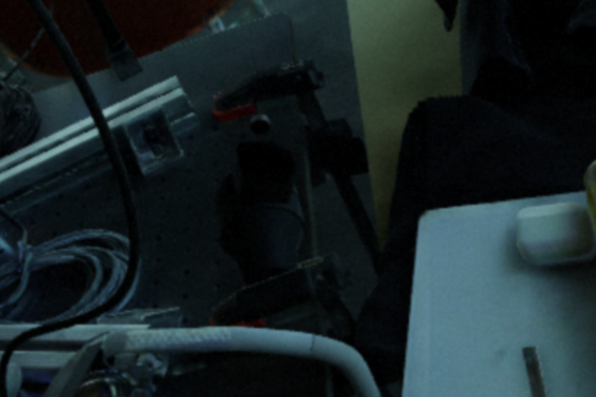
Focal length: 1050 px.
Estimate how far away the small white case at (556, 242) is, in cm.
77.0
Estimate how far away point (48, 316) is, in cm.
83.5
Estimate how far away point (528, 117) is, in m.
0.882
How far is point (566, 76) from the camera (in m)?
0.904
